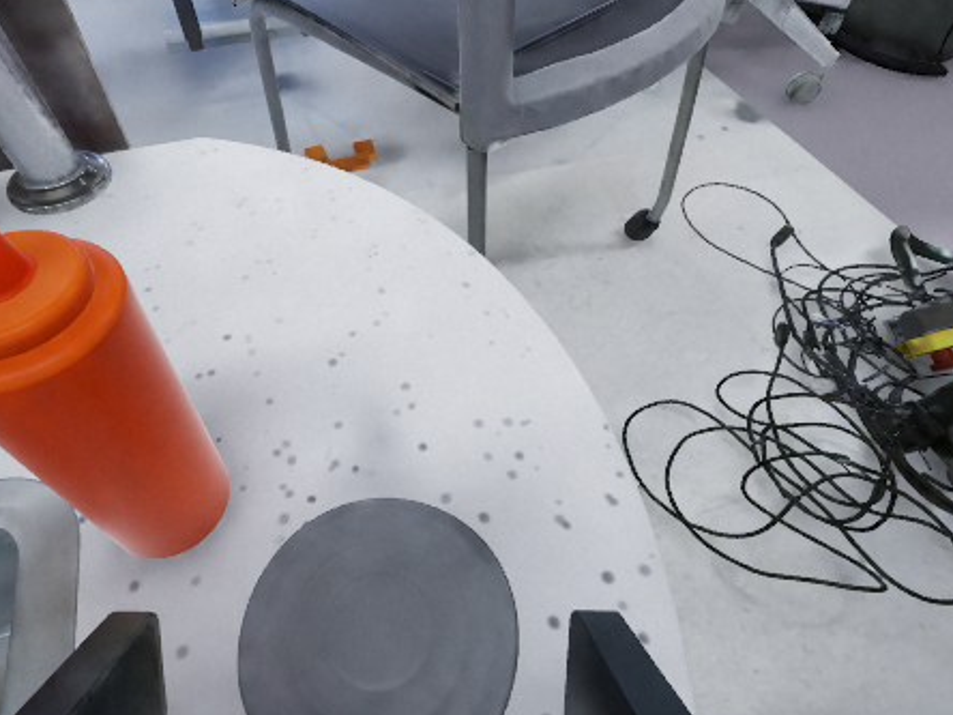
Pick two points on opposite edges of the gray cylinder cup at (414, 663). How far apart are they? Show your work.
Actual size ≈ 4.1 cm
Edge pixels: (246, 607), (510, 695)
Size in pixels = sqrt((510 - 246)^2 + (695 - 607)^2) = 278 px
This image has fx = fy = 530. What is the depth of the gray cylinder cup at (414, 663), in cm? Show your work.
Distance = focal length * actual size / size in pixels = 530 * 4.1 / 278 = 7.8 cm
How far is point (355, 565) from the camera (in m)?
0.09
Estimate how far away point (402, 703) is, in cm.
7.5
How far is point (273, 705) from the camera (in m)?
0.07
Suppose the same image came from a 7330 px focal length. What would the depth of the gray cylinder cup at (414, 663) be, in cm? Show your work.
Distance = focal length * actual size / size in pixels = 7330 * 4.1 / 278 = 108.1 cm
